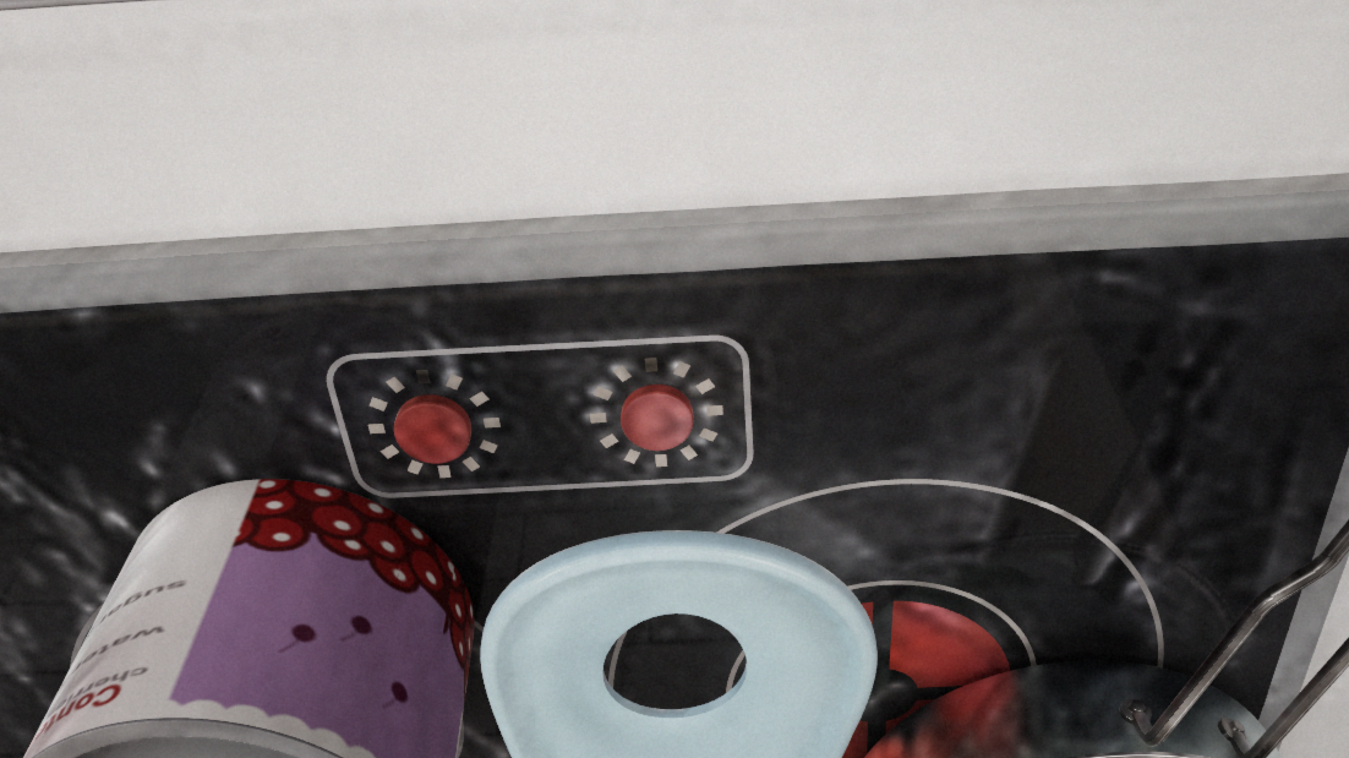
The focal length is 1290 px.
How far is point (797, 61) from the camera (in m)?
0.178
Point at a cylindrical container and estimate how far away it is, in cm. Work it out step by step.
Position in the image: (344, 634)
Edges: (98, 613), (467, 680)
Size in the image = sqrt((467 - 98)**2 + (680 - 613)**2) = 375 px
Physical size ~ 5.9 cm
Depth = focal length * physical size / size in the image = 1290 * 5.9 / 375 = 20.3 cm
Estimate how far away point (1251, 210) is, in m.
0.188
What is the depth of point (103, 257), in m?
0.194
